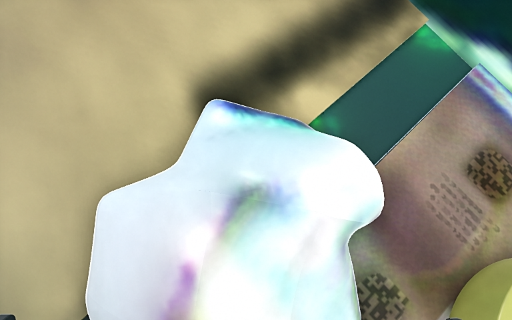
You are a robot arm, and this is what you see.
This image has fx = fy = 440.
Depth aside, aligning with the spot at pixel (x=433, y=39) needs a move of 4.1 inches to the right and 1.7 inches up.
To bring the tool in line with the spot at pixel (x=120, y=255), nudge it left.
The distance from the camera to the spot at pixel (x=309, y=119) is 8.2 inches.
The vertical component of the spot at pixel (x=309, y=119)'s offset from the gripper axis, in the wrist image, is 0.5 inches up.
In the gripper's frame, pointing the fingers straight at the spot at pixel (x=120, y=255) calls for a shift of 1.6 inches to the left and 0.5 inches down.
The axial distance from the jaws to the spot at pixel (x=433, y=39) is 6.4 inches.
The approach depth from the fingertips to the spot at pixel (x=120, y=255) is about 2.0 inches.
